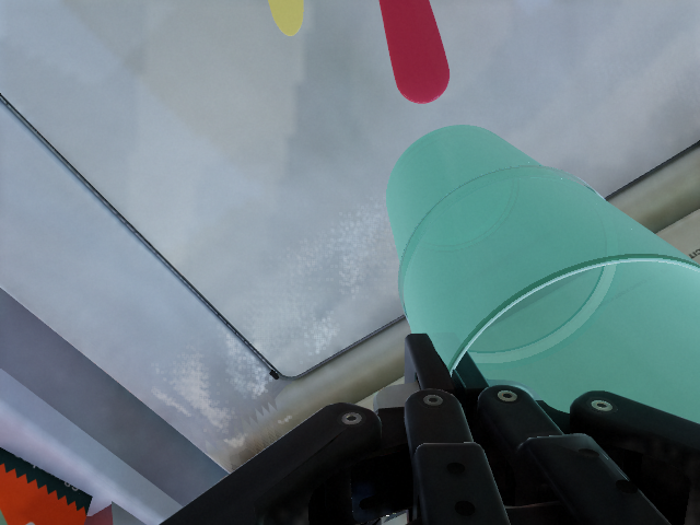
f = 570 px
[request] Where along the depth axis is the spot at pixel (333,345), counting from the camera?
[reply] Roughly 38.1 cm
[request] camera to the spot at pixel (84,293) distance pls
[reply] Roughly 34.1 cm
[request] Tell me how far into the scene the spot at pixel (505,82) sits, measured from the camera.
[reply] Roughly 30.9 cm
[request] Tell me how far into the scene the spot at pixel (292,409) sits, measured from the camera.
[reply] Roughly 39.7 cm
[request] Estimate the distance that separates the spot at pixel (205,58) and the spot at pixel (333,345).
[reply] Roughly 19.3 cm
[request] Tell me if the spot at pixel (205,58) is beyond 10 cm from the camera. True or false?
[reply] True
